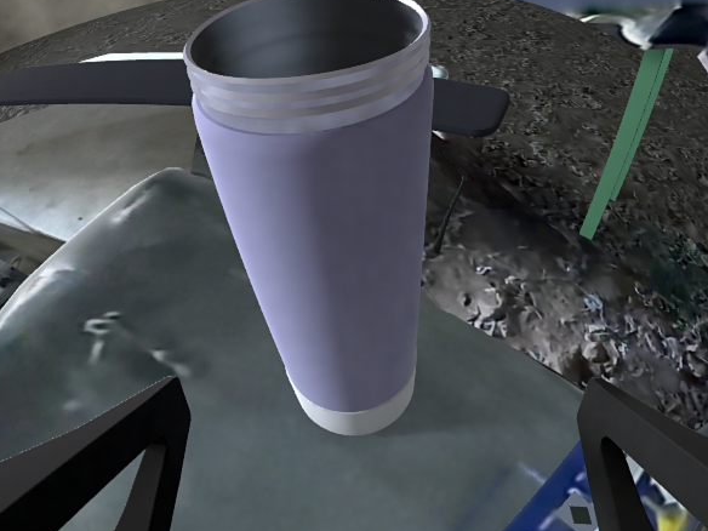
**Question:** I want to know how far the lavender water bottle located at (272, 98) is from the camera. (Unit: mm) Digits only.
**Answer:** 96

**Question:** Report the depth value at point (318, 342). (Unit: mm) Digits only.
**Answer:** 170

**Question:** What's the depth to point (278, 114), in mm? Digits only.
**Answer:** 99

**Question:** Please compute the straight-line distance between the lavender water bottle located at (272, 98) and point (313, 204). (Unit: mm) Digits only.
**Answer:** 30

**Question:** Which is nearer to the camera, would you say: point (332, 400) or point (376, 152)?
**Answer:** point (376, 152)

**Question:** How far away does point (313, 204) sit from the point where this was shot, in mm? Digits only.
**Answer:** 117

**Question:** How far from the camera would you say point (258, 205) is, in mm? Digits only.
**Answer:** 120

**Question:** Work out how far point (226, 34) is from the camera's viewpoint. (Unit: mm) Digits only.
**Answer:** 128

